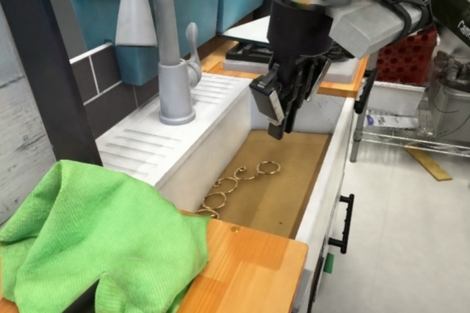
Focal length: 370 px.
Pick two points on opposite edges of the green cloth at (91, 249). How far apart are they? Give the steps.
True size: about 16.6 cm
Edges: (0, 259), (205, 237)
Size in pixels = sqrt((205 - 0)^2 + (259 - 237)^2) = 206 px
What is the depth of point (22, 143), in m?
0.322
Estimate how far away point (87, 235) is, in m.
0.286
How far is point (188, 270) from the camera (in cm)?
25.5
